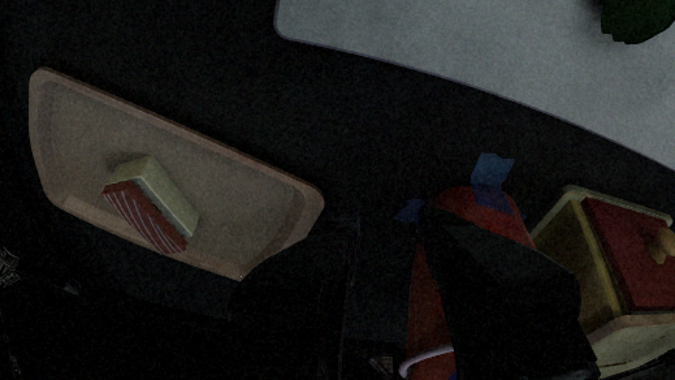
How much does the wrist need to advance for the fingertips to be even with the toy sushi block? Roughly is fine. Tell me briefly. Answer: About 5 cm along the axis.
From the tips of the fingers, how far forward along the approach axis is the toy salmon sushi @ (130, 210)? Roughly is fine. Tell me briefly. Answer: Approx. 5 cm.
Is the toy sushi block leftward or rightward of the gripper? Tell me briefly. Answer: Hmm, left.
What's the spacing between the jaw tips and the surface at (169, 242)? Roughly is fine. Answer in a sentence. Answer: I'd put it at 17 cm.
